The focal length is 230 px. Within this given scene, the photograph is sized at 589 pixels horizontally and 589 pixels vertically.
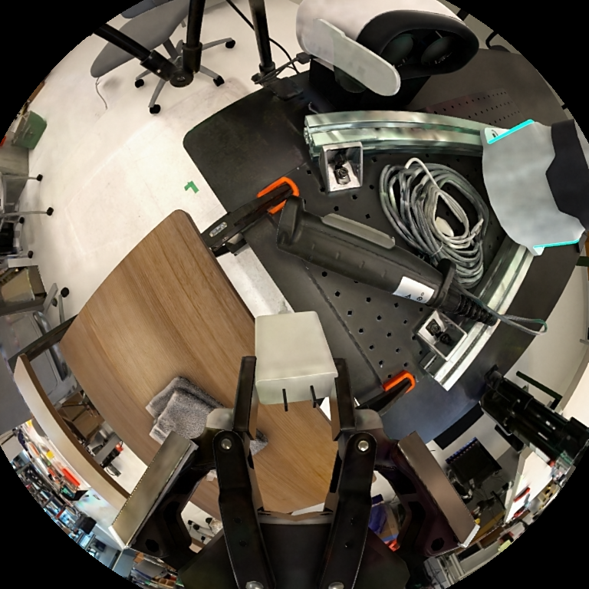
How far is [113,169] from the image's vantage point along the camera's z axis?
89.8cm

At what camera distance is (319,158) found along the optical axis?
20.7 cm

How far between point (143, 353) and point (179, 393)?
3.70 inches

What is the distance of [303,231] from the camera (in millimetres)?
189

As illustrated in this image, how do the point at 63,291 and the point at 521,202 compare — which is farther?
the point at 63,291

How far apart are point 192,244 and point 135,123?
1.389 m

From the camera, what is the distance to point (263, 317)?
129mm

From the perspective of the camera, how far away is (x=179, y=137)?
88.9 cm

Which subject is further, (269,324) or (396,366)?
(396,366)

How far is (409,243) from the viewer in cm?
22.6

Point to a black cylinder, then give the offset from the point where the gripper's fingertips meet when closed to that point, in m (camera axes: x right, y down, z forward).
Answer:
(380,262), offset (0.074, -0.064, 0.075)

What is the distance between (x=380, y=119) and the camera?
0.576ft

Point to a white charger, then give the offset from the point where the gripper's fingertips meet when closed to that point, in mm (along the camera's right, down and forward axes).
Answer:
(278, 339), offset (-8, -13, 1)

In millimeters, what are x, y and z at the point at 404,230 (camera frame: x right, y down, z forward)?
(120, -70, 221)

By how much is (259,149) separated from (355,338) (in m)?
0.247

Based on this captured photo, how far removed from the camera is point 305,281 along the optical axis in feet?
0.820

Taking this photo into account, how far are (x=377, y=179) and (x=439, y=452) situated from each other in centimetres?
191.0

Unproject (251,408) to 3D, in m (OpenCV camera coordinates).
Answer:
(-0.018, 0.048, 0.087)
